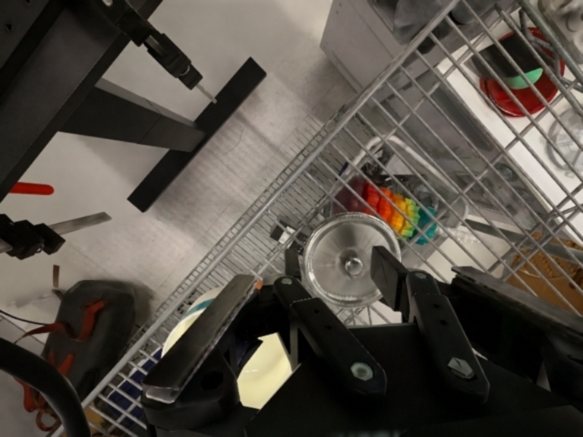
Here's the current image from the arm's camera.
The point at (527, 128) lies at roughly 11.4 in from the camera.
The z-distance from the camera to the point at (237, 20) is 35.6 in.
From the point at (527, 128) to the point at (412, 111) it is 5.0 in.
The camera is separated from the point at (293, 218) by 40.7 in.
The scene depth at the point at (98, 181) is 38.8 in.
By my estimate, the point at (39, 403) is 33.1 in from the camera.
As for the point at (412, 111) and the point at (150, 404), the farther away is the point at (412, 111).
